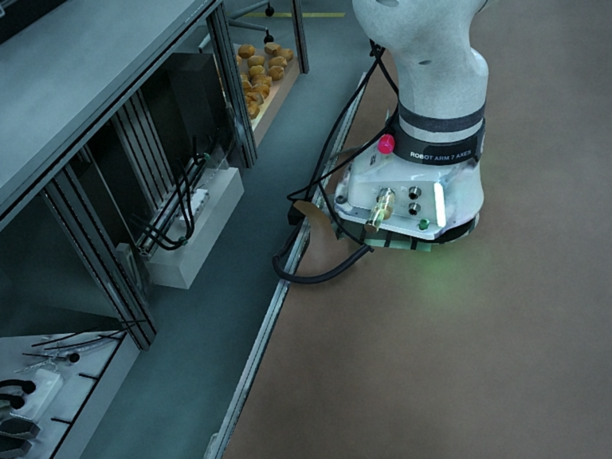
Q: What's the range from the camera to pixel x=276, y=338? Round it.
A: 0.7 m
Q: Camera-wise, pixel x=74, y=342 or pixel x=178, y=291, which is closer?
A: pixel x=74, y=342
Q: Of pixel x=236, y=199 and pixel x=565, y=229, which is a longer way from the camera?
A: pixel x=236, y=199
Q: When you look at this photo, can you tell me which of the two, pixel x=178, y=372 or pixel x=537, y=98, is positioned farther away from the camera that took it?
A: pixel x=178, y=372
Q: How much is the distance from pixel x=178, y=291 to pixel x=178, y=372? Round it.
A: 0.3 m
